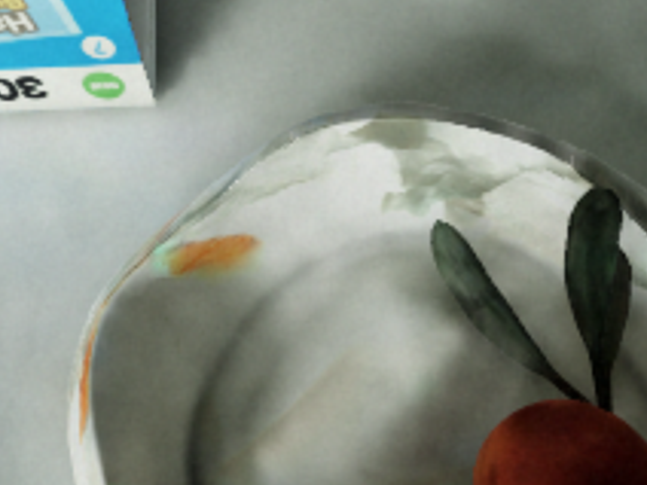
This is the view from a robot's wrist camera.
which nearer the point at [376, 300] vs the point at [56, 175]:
The point at [376, 300]
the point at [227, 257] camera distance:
12.7 in
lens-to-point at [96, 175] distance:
15.1 in
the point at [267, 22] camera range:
17.4 in
